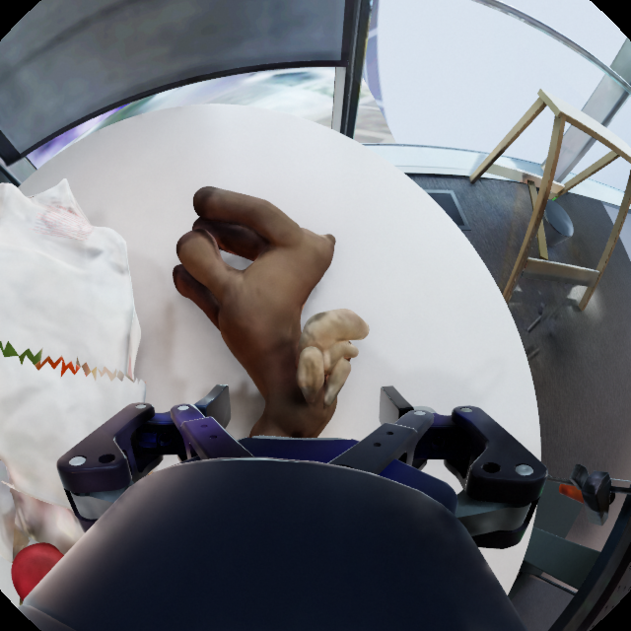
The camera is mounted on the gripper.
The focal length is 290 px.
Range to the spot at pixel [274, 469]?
3.2 cm
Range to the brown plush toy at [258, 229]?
19.3 cm
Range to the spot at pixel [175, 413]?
10.1 cm
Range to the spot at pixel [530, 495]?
4.9 cm
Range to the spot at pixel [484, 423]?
8.7 cm
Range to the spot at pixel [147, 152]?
29.5 cm
